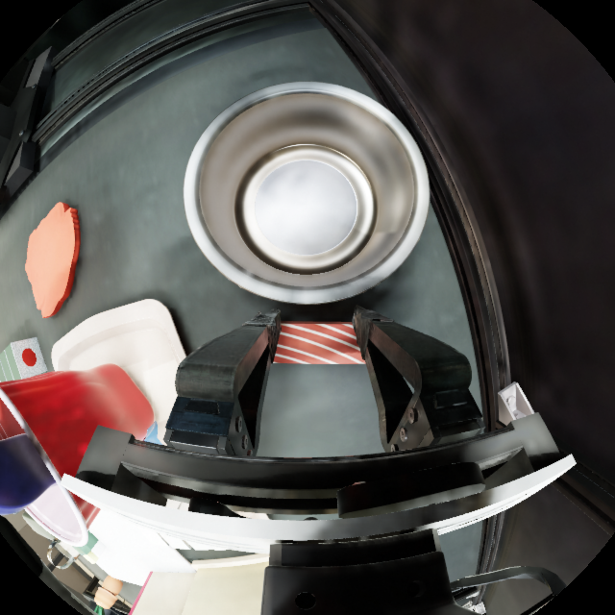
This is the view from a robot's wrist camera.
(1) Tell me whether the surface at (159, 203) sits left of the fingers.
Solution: Yes.
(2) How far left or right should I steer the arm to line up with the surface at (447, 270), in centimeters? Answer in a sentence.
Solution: I need to move sideways to line up with the surface at (447, 270), and the move is 9.3 cm to the right.
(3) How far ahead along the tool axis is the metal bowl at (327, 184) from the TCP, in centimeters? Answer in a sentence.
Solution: For the fingertips to be even with the metal bowl at (327, 184), the arm must advance 5.3 cm.
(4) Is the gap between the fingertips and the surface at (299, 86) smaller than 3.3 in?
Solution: No.
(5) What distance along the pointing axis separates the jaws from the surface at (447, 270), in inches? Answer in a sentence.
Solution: Along the gripper's pointing direction, the surface at (447, 270) lies ahead of the fingertips by 1.0 in.
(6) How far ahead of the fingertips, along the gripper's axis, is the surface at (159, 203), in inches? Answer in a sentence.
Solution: Measured along the approach axis, the fingertips are short of the surface at (159, 203) by 2.0 in.
